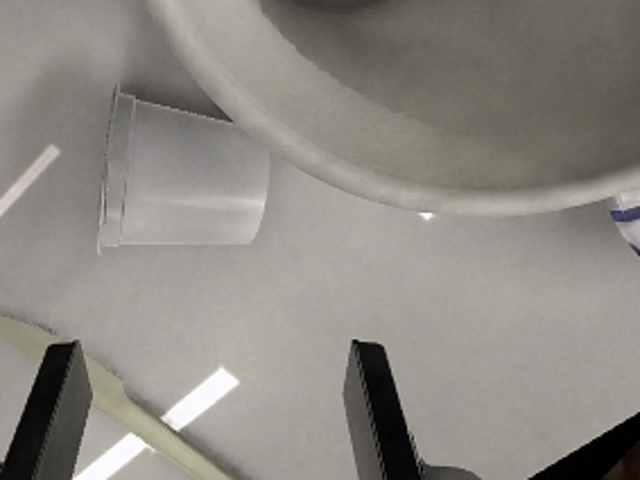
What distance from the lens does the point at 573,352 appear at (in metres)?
0.240

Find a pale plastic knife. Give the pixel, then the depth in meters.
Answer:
(166, 435), 0.226 meters

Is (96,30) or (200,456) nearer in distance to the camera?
(96,30)

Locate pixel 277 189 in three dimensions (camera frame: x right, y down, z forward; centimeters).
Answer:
(-1.7, -1.8, 18.6)

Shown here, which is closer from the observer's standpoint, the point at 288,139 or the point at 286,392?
the point at 288,139

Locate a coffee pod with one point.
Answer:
(195, 161)

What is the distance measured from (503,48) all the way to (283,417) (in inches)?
7.09

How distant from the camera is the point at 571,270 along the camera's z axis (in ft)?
0.724

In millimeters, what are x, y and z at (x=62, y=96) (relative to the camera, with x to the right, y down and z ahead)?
(-84, -47, 158)

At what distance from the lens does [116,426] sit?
0.225 metres

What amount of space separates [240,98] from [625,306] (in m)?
0.220

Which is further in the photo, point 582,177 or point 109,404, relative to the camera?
point 109,404

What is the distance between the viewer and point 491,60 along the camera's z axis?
103 millimetres

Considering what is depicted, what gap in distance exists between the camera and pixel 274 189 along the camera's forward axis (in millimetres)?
186

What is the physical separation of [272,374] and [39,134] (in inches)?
5.14

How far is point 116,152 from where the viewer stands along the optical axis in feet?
0.419

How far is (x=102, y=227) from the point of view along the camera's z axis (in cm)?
13.4

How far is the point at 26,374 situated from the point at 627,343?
0.246m

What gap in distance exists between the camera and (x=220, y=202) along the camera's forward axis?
0.143 meters
